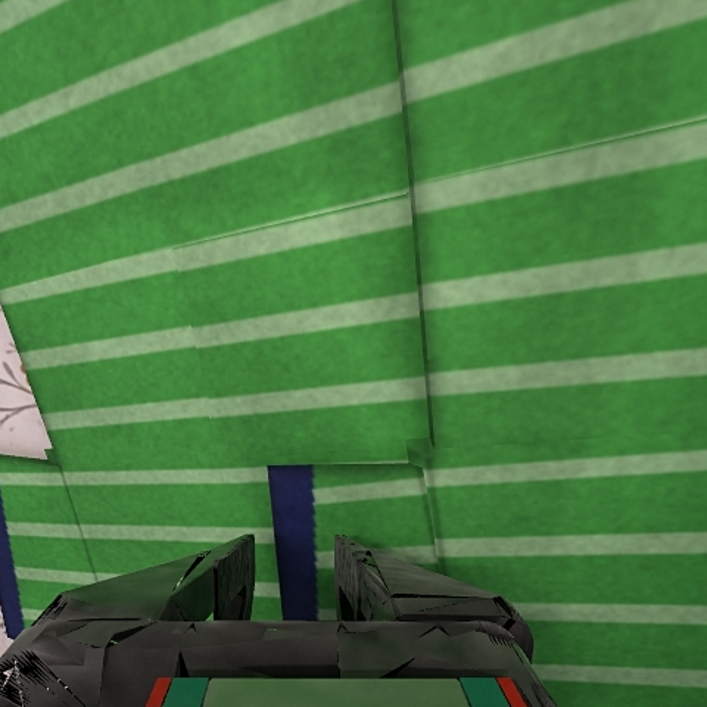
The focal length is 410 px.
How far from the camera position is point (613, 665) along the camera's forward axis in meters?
0.138

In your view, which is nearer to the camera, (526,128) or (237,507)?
(526,128)

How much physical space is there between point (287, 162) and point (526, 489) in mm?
121

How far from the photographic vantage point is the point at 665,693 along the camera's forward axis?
0.451ft

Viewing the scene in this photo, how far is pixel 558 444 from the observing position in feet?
0.415

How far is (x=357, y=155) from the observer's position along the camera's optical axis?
122mm

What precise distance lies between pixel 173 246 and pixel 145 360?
0.137ft

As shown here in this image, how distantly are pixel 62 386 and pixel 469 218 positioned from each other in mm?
155

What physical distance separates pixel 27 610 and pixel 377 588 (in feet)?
0.735

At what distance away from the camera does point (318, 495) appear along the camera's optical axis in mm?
140

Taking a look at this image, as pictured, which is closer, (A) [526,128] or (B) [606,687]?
(A) [526,128]

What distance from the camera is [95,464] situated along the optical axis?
156mm

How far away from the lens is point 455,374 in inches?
4.95

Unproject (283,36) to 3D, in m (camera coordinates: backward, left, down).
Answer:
(-0.119, 0.020, -0.083)

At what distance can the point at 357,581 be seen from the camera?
8.3cm

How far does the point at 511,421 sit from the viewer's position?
12.7 cm

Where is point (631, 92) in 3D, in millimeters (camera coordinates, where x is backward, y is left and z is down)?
(-109, -61, -58)

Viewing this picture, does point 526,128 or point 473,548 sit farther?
point 473,548

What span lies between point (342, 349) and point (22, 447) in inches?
6.03

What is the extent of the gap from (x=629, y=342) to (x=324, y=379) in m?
0.084

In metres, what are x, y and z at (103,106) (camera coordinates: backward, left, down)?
(-0.128, 0.077, -0.075)
